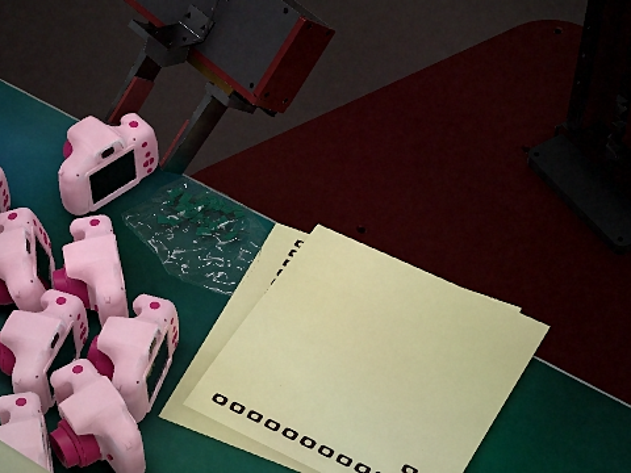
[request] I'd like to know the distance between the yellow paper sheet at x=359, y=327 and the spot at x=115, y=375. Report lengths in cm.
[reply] 19 cm.
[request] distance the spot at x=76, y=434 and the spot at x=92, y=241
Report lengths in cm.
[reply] 15 cm.
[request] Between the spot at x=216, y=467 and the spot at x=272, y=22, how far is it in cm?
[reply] 32 cm.
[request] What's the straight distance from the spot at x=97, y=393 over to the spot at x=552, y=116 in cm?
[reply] 97 cm.
